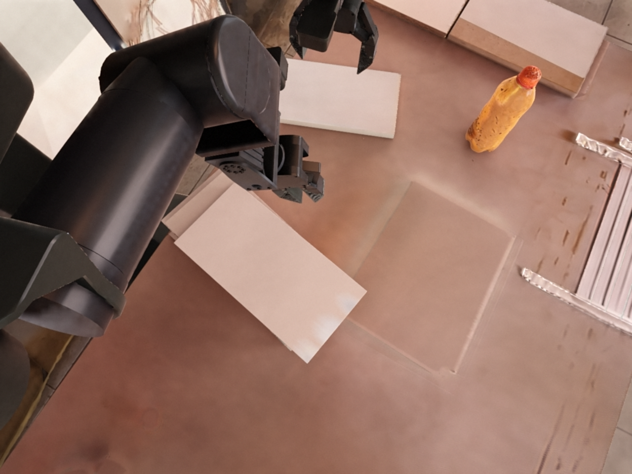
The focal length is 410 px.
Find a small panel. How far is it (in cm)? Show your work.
Position in the image: (303, 292)
Edges: (201, 214), (337, 327)
Size in the image = sqrt((337 - 201)^2 + (327 - 214)^2) = 177 px
Physical size: about 29.6 cm
Depth = focal length * physical size / size in the image = 410 * 29.6 / 177 = 68.6 cm
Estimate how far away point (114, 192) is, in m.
0.247
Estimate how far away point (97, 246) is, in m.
0.233
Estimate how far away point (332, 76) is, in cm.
85.2
